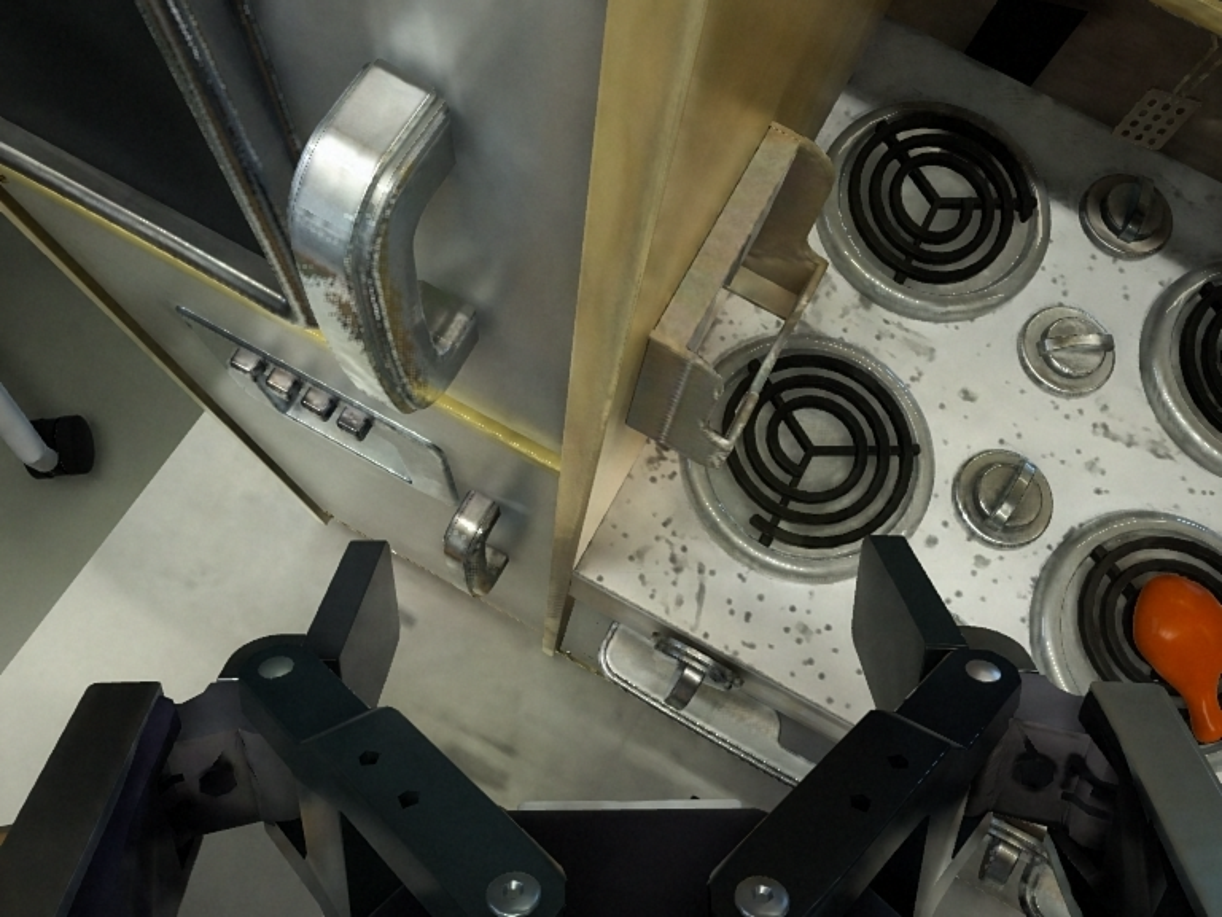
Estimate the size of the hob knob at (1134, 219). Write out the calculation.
Real span ≈ 3.6 cm
Opposite edges: (1120, 183), (1143, 240)
Apparent span = √((1143 − 1120)² + (240 − 183)²) = 61 px
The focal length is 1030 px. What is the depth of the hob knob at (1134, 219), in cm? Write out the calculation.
Depth = focal length × real span / apparent span = 1030 × 3.6 / 61 = 60.8 cm
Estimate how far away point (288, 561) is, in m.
1.061
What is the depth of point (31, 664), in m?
1.016
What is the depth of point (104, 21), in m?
0.215
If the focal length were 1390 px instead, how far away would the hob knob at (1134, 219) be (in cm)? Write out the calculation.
Depth = focal length × real span / apparent span = 1390 × 3.6 / 61 = 82.0 cm
